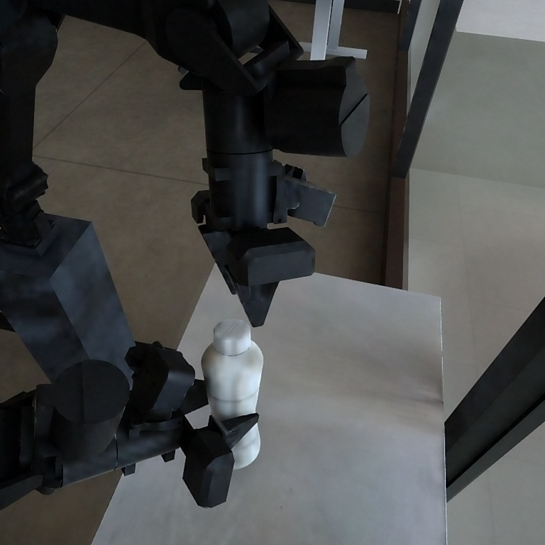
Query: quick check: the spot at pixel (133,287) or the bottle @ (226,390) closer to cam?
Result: Of the spot at pixel (133,287) and the bottle @ (226,390), the lower depth value goes to the bottle @ (226,390).
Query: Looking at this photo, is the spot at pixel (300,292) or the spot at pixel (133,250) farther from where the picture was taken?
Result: Seen from the camera, of the spot at pixel (300,292) and the spot at pixel (133,250) the further one is the spot at pixel (133,250).
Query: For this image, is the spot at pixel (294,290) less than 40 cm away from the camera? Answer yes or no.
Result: No.
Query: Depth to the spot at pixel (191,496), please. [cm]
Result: The camera's distance to the spot at pixel (191,496) comes out to 53.9 cm.
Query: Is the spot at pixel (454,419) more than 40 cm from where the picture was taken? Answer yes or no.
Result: Yes.
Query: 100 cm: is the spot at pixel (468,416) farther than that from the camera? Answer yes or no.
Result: No.
